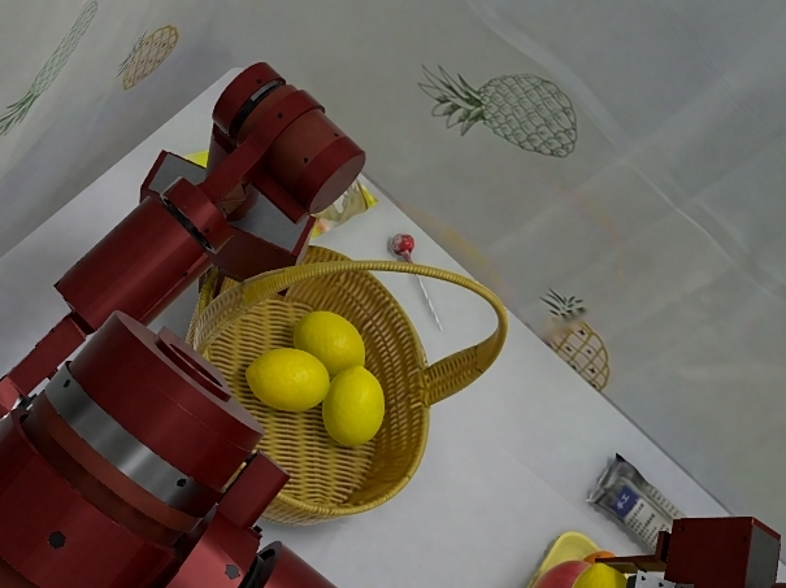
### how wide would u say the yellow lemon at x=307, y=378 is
7.8 cm.

